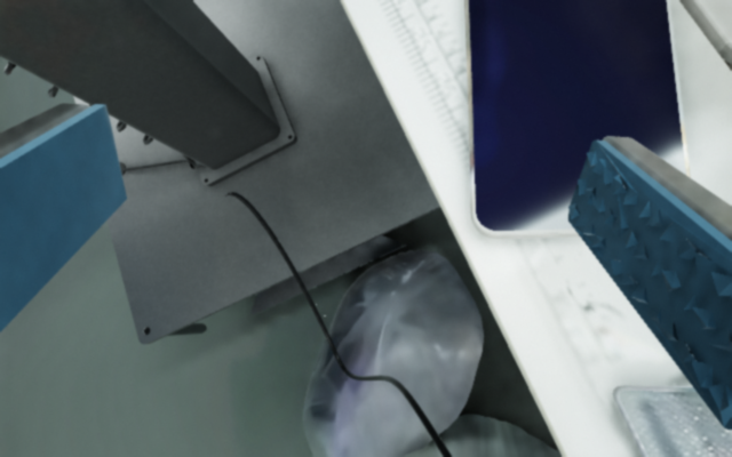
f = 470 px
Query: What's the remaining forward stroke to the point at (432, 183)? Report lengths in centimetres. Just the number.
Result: 9.0
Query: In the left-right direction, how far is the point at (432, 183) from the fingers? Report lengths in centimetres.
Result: right: 3.2
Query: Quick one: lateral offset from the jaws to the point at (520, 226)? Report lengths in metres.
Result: right: 0.062
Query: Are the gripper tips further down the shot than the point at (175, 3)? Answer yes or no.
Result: yes
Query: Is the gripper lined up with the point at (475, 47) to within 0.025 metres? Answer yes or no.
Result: no
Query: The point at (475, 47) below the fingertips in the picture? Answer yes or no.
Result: no
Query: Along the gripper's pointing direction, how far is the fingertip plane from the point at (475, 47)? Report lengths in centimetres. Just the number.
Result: 11.5
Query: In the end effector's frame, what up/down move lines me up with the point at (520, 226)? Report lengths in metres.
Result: down: 0.051
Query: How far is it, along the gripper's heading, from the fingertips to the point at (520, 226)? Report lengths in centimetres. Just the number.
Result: 6.2
